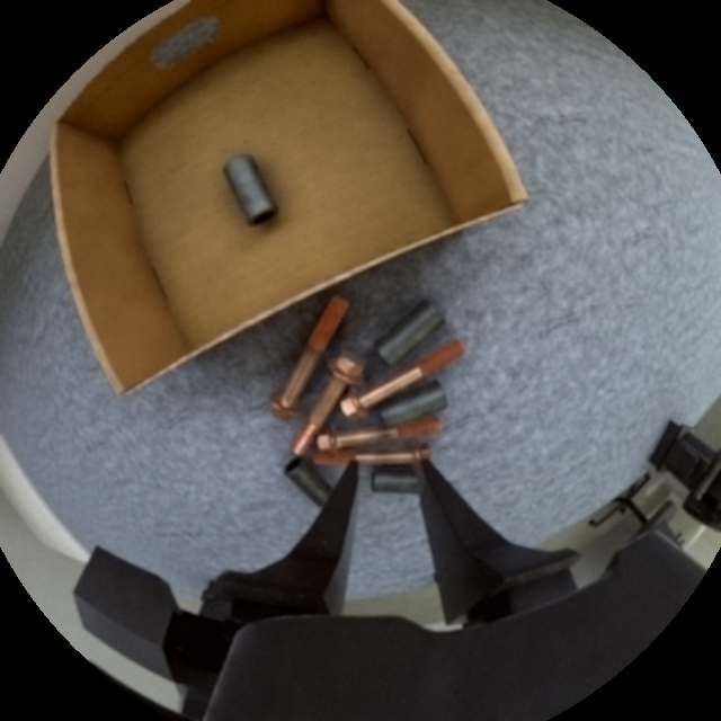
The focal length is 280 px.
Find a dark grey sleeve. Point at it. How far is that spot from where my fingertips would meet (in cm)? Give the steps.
Where the fingertips would meet: pixel (388, 467), depth ≈ 12.1 cm
Dark grey sleeve: pixel (389, 408), depth ≈ 14.9 cm
Ahead = object depth − fingertip depth = 14.9 − 12.1 = 2.8 cm
Right of the fingertips ≈ 0.3 cm
Down from the fingertips ≈ -2.3 cm
Straight-line distance = √(ahead² + right² + down²) = √(2.8² + 0.3² + (-2.3)²) = 3.6 cm
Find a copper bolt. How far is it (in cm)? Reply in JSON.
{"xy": [352, 362], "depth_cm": 13.8}
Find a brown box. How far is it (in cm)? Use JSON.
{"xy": [179, 275], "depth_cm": 13.6}
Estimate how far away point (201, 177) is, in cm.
11.8
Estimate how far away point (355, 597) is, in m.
0.256
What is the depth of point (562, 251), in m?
0.133
